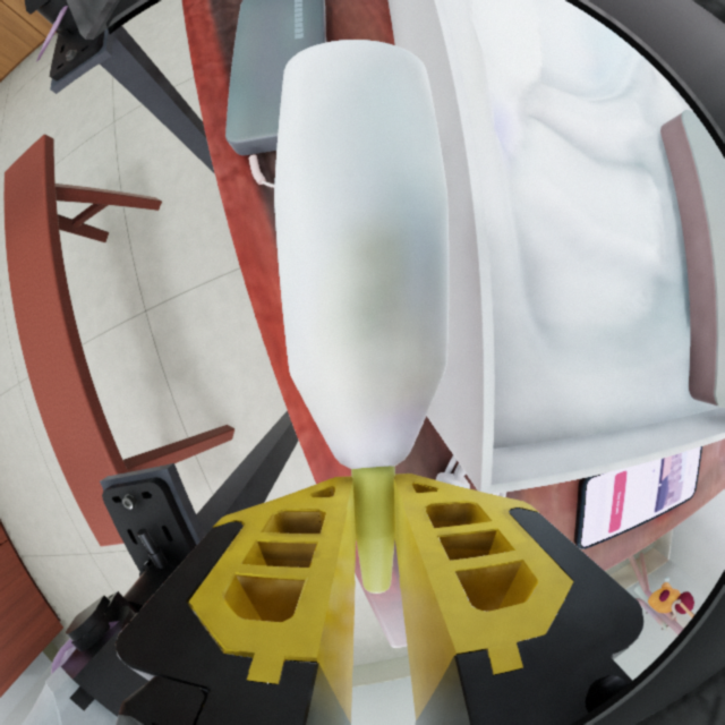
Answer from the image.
[request] Estimate the distance from the camera to pixel [209, 255].
[reply] 38.8 inches
[request] Find the distance between pixel [566, 22] and pixel [308, 333].
[reply] 12.3 inches
[request] Depth to pixel [386, 393], please.
[reply] 3.1 inches
[request] How far into the scene is pixel [308, 333], counting from the camera?
[reply] 3.0 inches
